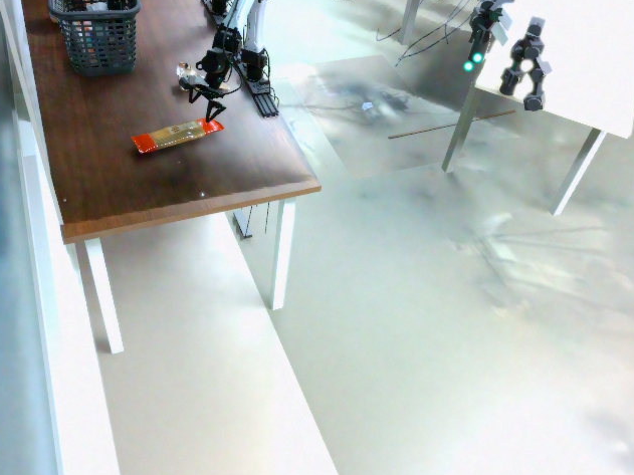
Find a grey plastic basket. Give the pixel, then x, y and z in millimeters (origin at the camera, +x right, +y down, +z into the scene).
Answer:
[124,66], at (-716, -634, 2317)

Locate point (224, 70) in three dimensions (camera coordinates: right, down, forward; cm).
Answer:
(-30.2, -54.4, 203.3)

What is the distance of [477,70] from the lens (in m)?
2.880

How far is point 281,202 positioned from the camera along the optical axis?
2.166 m

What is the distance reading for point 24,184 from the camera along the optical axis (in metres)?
1.390

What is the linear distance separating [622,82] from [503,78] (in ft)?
2.072

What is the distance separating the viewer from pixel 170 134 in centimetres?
211.1

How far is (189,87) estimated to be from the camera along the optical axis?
202.0cm

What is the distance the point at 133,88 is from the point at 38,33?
52.3 centimetres

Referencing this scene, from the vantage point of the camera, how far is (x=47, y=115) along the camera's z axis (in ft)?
7.056

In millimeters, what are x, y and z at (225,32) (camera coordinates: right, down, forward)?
(-287, -643, 1954)

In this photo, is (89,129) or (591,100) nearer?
(89,129)

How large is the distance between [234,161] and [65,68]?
79.8cm

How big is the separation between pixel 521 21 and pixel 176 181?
1.501 meters

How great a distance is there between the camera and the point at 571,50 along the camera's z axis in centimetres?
290.7

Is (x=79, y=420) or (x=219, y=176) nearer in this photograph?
(x=79, y=420)

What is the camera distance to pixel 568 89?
8.771 ft

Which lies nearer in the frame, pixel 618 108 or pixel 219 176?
pixel 219 176
